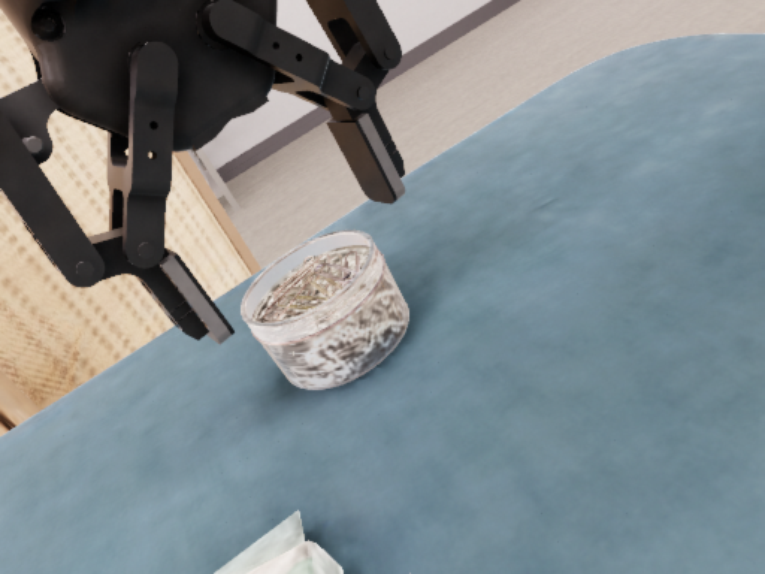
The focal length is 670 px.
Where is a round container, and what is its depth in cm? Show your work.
Location: (323, 346)
Edges: (266, 349), (391, 274)
Size in pixels = √((391 − 266)² + (349 − 274)²) = 146 px
Physical size ≈ 5.6 cm
Depth = focal length × physical size ÷ size in pixels = 670 × 5.6 ÷ 146 = 25.7 cm
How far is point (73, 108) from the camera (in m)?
0.198
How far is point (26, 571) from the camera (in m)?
0.255
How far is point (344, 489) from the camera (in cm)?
21.4
